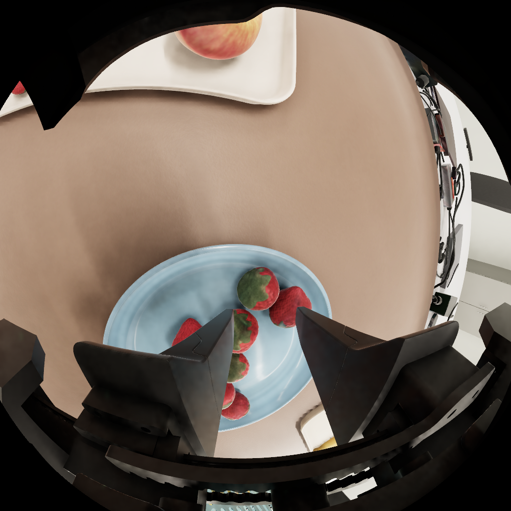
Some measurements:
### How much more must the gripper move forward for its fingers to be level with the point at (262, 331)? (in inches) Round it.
Still 2 inches.

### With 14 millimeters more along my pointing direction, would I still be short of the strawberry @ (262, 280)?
Yes

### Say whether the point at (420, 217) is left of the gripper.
No

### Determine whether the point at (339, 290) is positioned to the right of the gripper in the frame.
Yes

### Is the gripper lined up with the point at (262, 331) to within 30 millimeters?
No

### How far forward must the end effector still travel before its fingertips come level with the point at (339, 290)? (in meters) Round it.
0.10 meters.

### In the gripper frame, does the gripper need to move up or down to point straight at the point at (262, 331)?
It's down in the gripper's frame.

